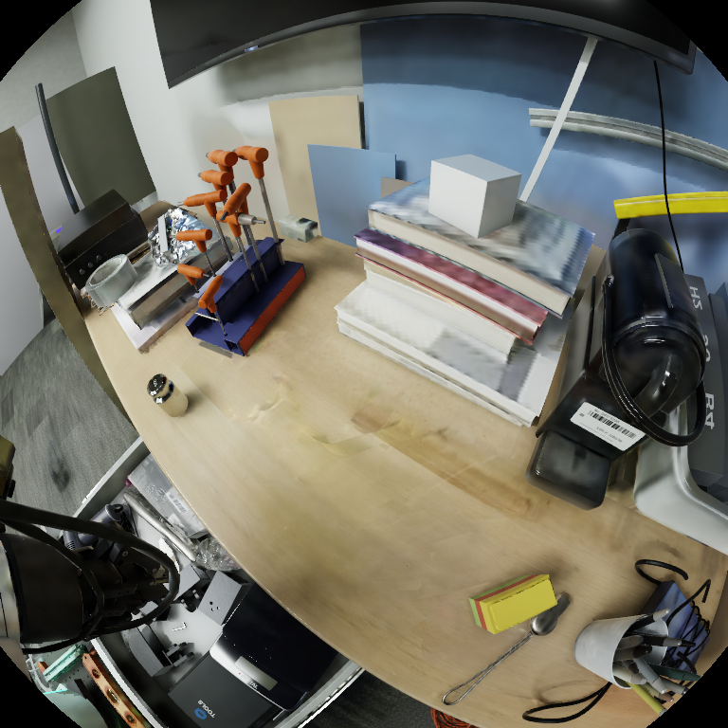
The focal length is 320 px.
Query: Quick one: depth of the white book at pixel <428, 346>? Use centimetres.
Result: About 35.4 cm from the camera.
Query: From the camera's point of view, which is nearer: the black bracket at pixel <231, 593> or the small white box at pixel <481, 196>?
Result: The small white box is in front.
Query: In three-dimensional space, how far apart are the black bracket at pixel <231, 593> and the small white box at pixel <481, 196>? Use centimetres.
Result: Best guess: 56.1 cm.
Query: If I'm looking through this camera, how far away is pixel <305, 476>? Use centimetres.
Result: Pixel <305, 476> sits about 33.7 cm away.
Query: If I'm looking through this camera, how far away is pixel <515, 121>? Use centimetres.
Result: Looks like 46.5 cm.
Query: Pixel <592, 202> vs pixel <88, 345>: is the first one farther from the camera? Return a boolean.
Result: false
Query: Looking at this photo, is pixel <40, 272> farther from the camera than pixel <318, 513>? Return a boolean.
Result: true
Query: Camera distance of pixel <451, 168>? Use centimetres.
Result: Pixel <451, 168> sits about 25.8 cm away.
